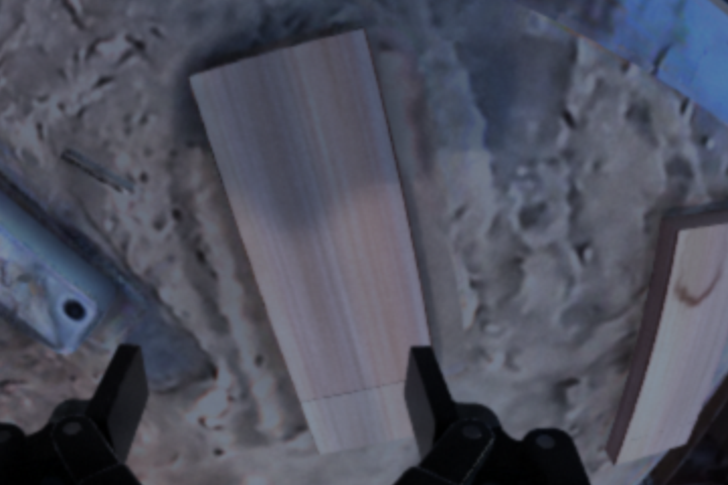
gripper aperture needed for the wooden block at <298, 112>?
8 cm
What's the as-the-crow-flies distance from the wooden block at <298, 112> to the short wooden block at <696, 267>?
25 cm
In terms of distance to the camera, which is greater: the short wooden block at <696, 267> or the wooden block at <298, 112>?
The short wooden block
